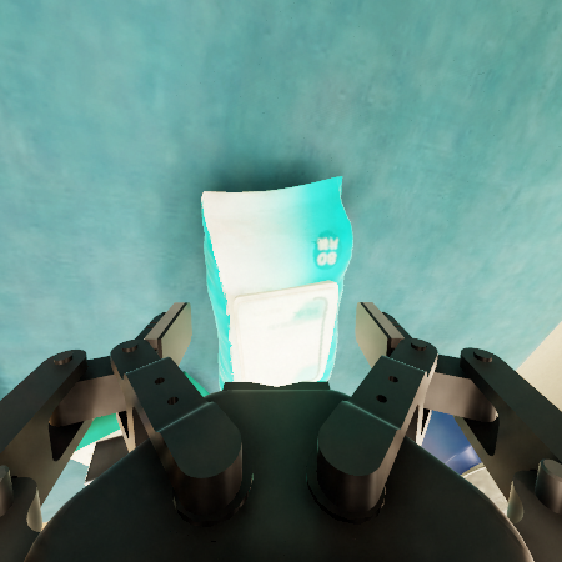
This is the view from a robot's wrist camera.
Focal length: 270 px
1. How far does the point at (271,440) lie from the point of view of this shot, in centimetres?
7
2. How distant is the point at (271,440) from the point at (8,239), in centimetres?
19
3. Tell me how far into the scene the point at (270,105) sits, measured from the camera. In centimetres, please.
14
